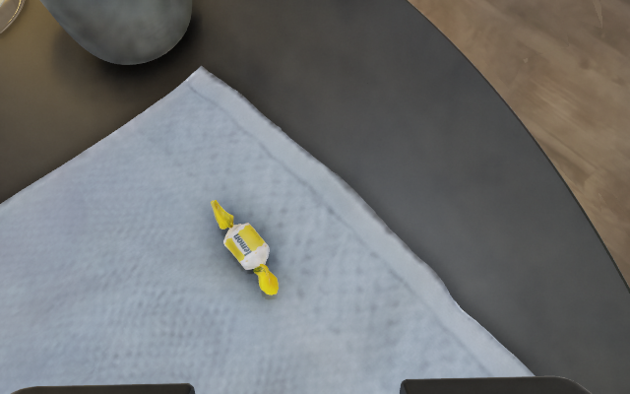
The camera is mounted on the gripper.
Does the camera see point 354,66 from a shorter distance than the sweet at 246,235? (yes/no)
no
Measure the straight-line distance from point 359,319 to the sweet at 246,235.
That's roughly 6.6 centimetres.
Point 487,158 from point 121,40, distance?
My estimate is 21.1 centimetres.
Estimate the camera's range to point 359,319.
21.9 centimetres from the camera.
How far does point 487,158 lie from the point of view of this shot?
Approximately 25.4 centimetres.
